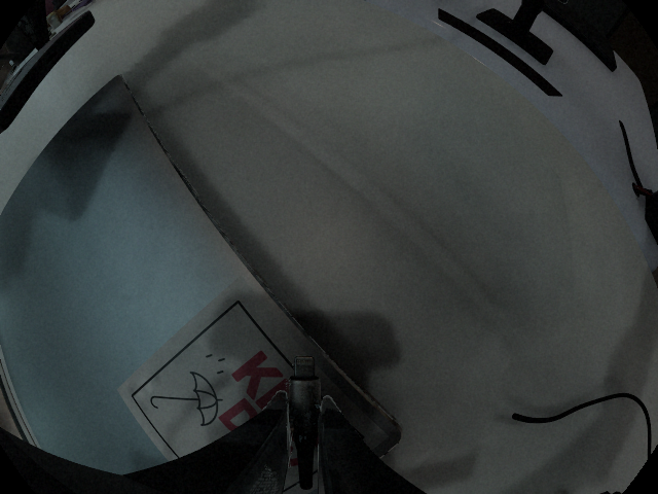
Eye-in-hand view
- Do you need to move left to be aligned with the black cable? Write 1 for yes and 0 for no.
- 0
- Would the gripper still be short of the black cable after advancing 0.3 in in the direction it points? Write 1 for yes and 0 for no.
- 1
